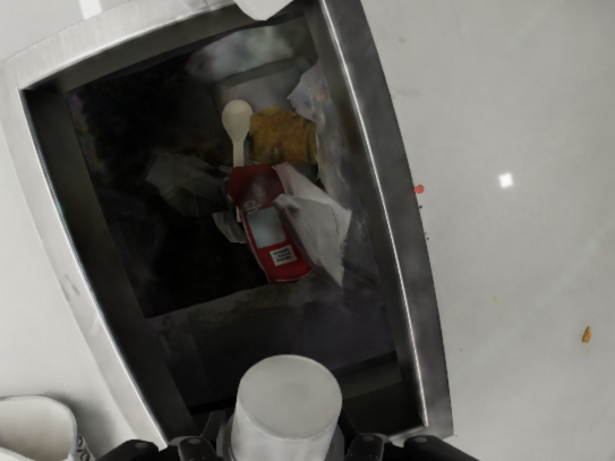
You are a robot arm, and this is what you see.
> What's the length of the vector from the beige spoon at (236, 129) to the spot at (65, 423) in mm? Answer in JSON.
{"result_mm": 360}
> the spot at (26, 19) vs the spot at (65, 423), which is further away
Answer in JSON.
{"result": "spot at (65, 423)"}
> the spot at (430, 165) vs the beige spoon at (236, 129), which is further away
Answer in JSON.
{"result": "beige spoon at (236, 129)"}
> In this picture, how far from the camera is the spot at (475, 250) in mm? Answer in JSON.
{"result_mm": 217}
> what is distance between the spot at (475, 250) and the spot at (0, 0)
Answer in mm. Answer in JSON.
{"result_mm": 282}
